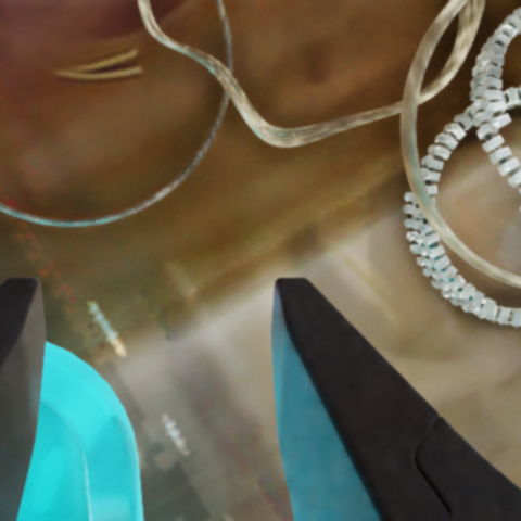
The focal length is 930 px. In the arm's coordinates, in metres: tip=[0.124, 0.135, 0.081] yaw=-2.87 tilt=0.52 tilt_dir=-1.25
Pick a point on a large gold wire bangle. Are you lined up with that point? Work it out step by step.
Large gold wire bangle: at (15, 213)
Where the gripper would land: (184, 242)
Gap right in the image ≈ -0.048 m
Gap up in the image ≈ 0.008 m
Image right, in the arm's axes = (cos(yaw), sin(yaw)) = (cos(-2.87), sin(-2.87)) = (-0.963, -0.268)
Image up, in the arm's axes = (-sin(yaw), cos(yaw)) = (0.268, -0.963)
Move = gap right × image right + gap up × image up = -0.048 × (-0.963, -0.268) + 0.008 × (0.268, -0.963) = (0.048, 0.005) m
New position = tip + move = (0.124, 0.135) + (0.048, 0.005) = (0.172, 0.140) m
Length of the move = √(0.048² + 0.005²) = 0.048 m
Lined up (within 0.02 m)? 0.048 ≥ 0.02, so no
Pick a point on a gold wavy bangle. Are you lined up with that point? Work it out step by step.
Gold wavy bangle: at (212, 64)
Where the gripper would land: (184, 242)
Gap right in the image ≈ 0.008 m
Gap up in the image ≈ 0.046 m
Image right, in the arm's axes = (cos(yaw), sin(yaw)) = (cos(-2.87), sin(-2.87)) = (-0.963, -0.268)
Image up, in the arm's axes = (-sin(yaw), cos(yaw)) = (0.268, -0.963)
Move = gap right × image right + gap up × image up = 0.008 × (-0.963, -0.268) + 0.046 × (0.268, -0.963) = (0.005, -0.046) m
New position = tip + move = (0.124, 0.135) + (0.005, -0.046) = (0.129, 0.089) m
Length of the move = √(0.005² + (-0.046)²) = 0.046 m
Lined up (within 0.02 m)? 0.046 ≥ 0.02, so no
